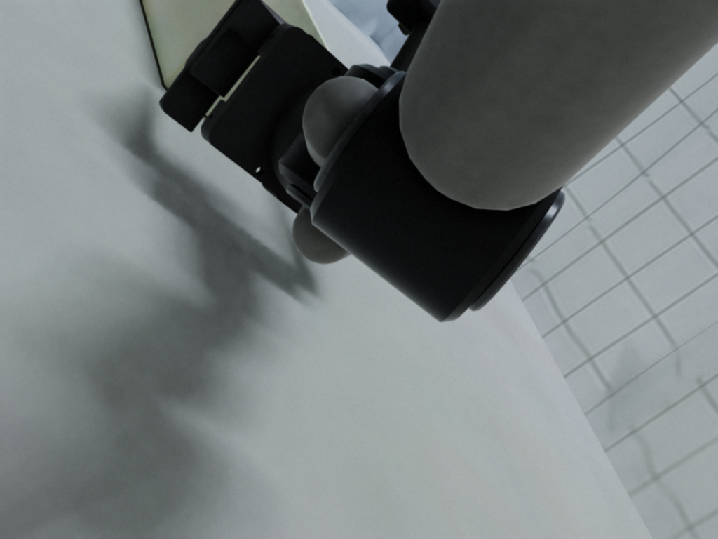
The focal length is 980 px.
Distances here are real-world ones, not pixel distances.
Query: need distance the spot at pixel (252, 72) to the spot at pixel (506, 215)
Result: Straight line: 7.7 inches.
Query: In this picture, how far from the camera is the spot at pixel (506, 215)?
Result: The camera is 10.8 inches from the spot at pixel (506, 215).
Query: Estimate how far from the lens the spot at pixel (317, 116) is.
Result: Roughly 11.7 inches.
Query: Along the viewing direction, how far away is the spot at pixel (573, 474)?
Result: Roughly 25.7 inches from the viewpoint.
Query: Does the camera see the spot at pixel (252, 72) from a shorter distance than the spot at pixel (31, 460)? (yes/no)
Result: no
